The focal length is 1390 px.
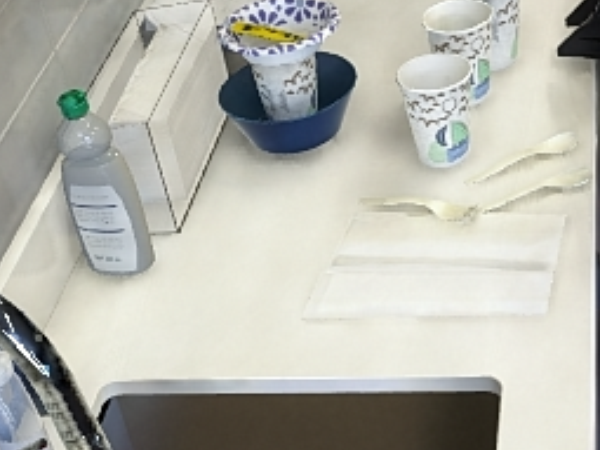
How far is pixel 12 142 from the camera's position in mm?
1506

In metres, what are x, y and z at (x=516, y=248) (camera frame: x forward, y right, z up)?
(1.499, 0.232, -0.025)

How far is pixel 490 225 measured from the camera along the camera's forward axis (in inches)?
60.62

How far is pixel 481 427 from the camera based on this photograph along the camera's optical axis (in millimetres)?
1394

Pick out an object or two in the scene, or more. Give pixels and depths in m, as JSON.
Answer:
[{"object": "purple patterned bowl", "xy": [309, 10], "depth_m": 1.742}, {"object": "dish soap bottle", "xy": [107, 248], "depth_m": 1.562}, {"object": "white napkins", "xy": [462, 255], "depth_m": 1.506}]

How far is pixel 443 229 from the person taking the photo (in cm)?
155.2

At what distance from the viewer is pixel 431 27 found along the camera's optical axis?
5.752 feet

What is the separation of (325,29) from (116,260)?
1.224ft

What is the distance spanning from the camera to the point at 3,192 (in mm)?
1478

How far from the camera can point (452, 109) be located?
1602mm

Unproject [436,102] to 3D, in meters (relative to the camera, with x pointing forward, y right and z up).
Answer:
(1.591, 0.155, 0.139)

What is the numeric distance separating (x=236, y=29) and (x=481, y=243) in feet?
1.39

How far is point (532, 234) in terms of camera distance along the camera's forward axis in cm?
151.2
